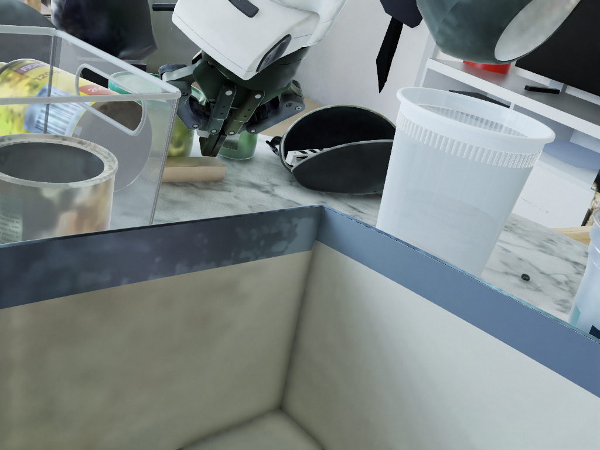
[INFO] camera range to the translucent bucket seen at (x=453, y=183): 43.9cm
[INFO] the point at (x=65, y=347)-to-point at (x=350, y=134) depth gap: 50.0cm
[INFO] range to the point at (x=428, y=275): 26.0cm
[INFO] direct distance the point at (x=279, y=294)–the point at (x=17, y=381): 11.8cm
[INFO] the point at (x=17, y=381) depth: 22.7cm
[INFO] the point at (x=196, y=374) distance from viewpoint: 28.5cm
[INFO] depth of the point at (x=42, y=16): 97.9cm
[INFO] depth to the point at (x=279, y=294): 29.9cm
